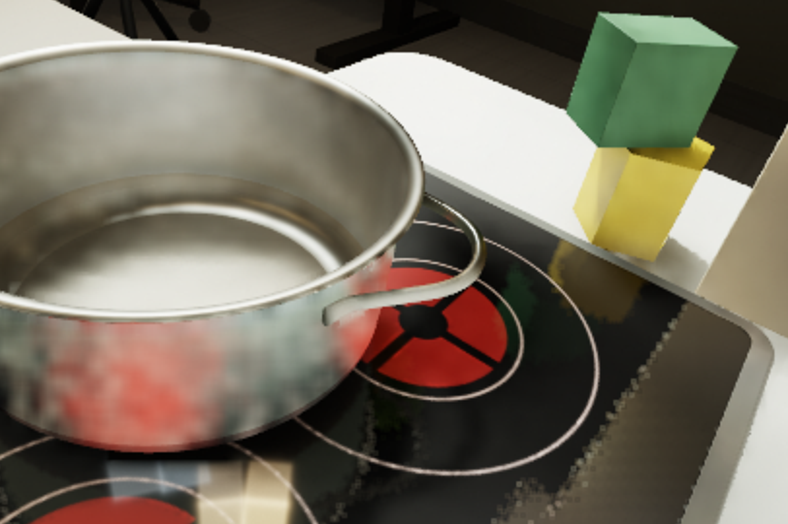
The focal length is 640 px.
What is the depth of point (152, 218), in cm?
21.1
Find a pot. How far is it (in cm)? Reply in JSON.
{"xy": [193, 196], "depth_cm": 22.0}
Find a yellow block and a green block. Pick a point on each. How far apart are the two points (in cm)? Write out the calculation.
Yellow block: pixel (622, 195), depth: about 23.1 cm
Green block: pixel (622, 78), depth: about 20.5 cm
Gap across the image: about 3.4 cm
Depth gap = 23.1 - 20.5 = 2.6 cm
Distance = sqrt(gap across the image^2 + depth gap^2) = sqrt(3.4^2 + 2.6^2) = 4.3 cm
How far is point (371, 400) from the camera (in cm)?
16.9
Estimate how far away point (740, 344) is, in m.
0.209
